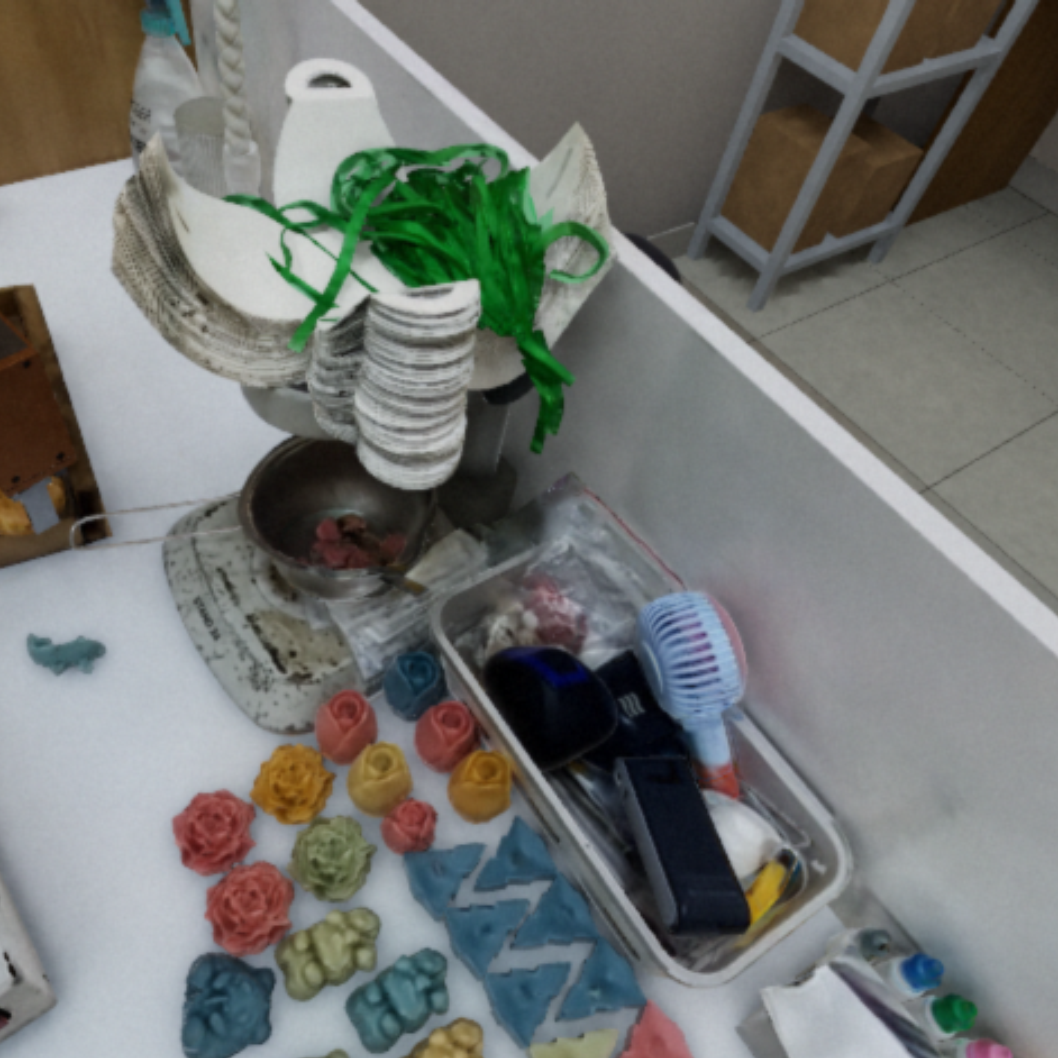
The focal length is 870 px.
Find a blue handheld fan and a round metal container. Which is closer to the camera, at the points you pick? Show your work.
Blue handheld fan: at (695, 632), depth: about 46.7 cm
Round metal container: at (322, 511), depth: about 62.5 cm
Compare the depths: 46.7 < 62.5
Answer: blue handheld fan
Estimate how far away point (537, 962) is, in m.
0.489
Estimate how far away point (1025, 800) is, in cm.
37.5
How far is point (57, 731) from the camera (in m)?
0.542
